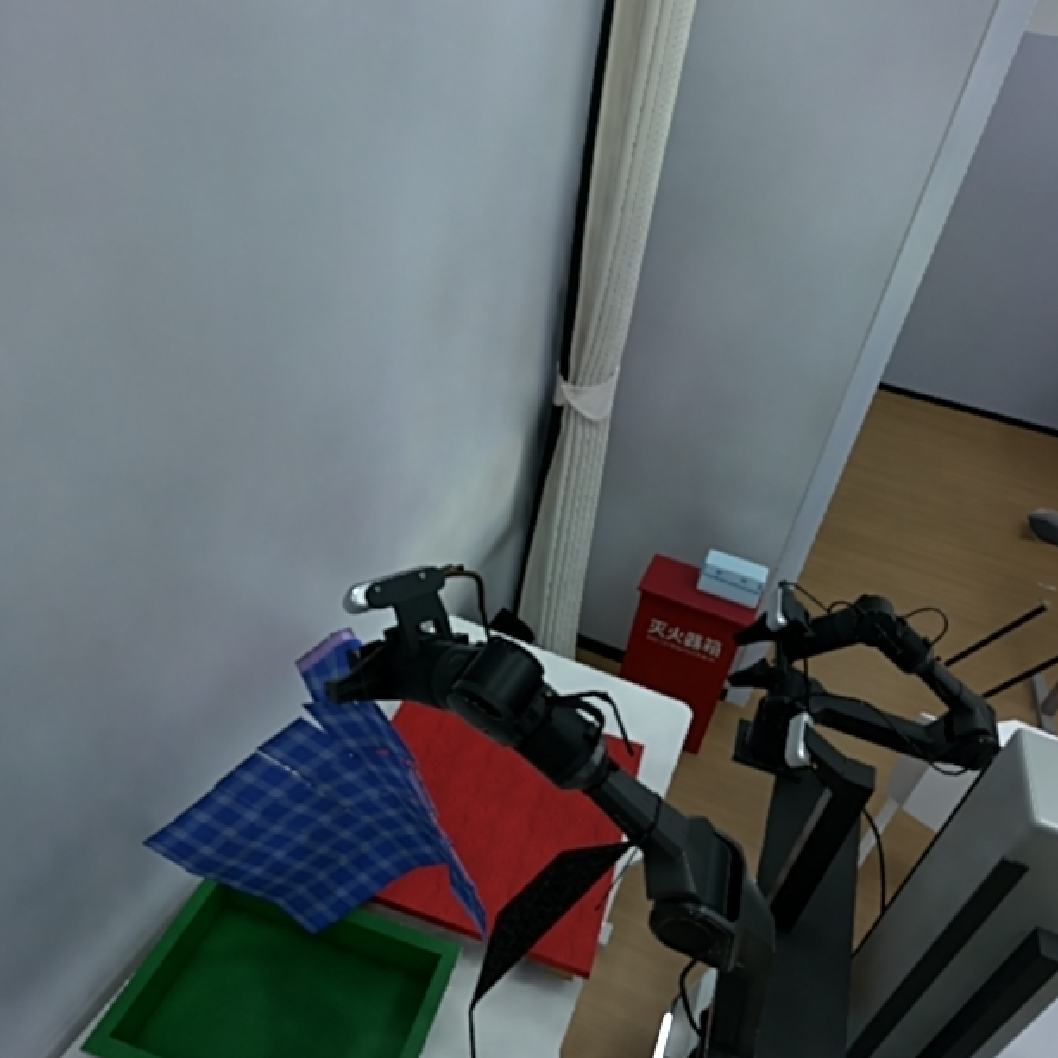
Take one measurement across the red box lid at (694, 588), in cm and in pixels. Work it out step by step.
Real size ≈ 34.3 cm
Edges: (645, 571), (757, 610)
Size in pixels = √((757 - 645)² + (610 - 571)²) = 119 px
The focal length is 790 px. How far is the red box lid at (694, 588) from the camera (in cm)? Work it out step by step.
Distance = focal length · real size / size in pixels = 790 · 34.3 / 119 = 227.7 cm
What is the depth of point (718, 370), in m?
2.241
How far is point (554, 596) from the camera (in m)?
2.357
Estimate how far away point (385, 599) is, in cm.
66.6
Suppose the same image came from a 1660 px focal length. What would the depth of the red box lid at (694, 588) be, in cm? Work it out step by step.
Distance = focal length · real size / size in pixels = 1660 · 34.3 / 119 = 478.5 cm
